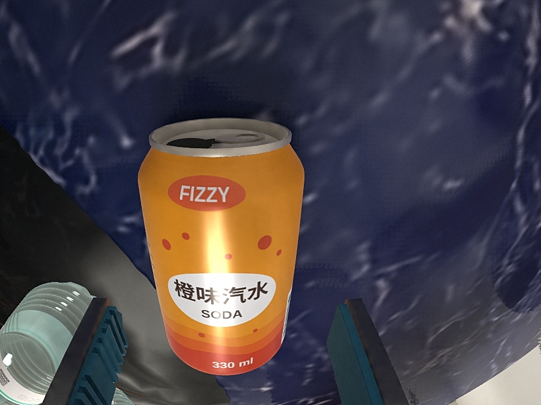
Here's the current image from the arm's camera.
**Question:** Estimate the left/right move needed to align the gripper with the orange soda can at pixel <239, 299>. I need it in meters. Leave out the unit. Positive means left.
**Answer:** -0.004

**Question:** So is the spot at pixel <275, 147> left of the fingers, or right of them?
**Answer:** right

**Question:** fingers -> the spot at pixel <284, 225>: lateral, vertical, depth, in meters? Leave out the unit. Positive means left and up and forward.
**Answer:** (-0.020, 0.028, 0.022)

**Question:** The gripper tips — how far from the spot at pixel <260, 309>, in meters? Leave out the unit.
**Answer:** 0.022

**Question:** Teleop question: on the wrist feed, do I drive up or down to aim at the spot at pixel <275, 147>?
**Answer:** up

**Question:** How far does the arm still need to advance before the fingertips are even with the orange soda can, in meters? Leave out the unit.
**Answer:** 0.013

